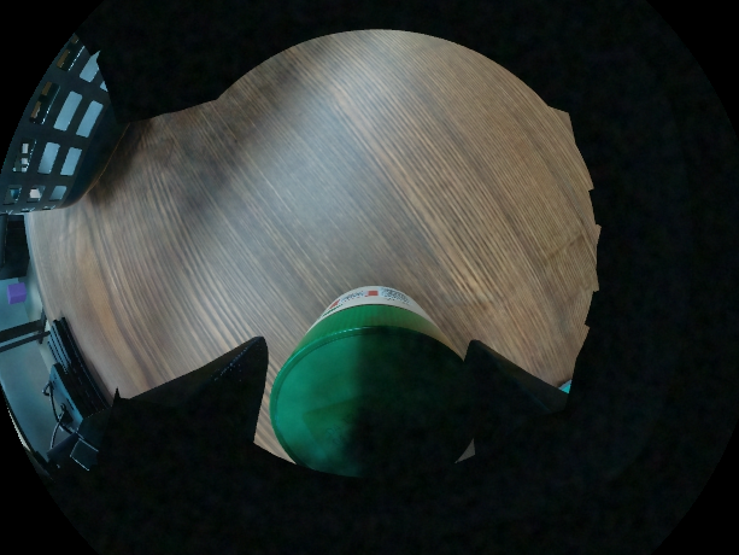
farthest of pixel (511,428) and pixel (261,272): pixel (261,272)
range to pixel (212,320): 6 inches
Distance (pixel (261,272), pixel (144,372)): 6 inches
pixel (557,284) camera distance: 6 inches
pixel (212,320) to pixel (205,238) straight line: 2 inches
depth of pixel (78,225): 6 inches
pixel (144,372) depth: 6 inches
